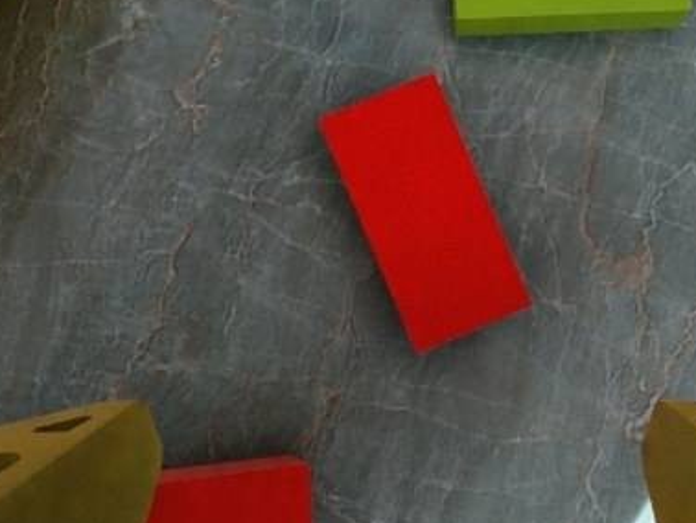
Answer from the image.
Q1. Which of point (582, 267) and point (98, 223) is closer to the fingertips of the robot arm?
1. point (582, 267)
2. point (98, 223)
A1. 1.

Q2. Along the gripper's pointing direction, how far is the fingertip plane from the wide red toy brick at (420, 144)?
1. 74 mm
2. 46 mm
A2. 1.

